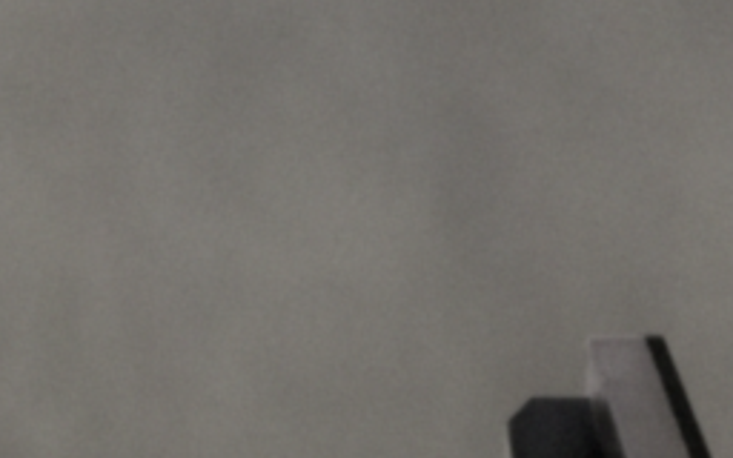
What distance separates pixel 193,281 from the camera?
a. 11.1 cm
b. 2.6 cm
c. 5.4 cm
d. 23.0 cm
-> d
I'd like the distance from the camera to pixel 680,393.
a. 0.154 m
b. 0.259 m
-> a
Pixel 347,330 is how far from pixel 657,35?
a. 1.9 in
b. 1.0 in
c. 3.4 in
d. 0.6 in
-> a
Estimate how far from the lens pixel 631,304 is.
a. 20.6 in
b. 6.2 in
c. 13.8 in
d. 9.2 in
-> d
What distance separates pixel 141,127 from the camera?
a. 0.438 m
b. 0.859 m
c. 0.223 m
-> c
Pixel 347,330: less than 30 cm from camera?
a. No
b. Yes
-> b
